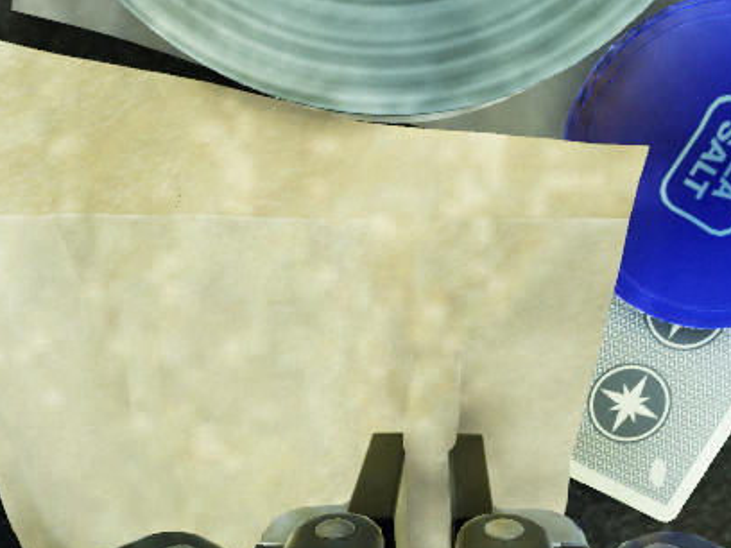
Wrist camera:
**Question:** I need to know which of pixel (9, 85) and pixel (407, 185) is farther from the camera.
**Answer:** pixel (9, 85)

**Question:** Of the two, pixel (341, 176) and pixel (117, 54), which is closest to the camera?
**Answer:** pixel (341, 176)

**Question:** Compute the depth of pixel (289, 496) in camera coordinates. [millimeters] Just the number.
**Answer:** 170

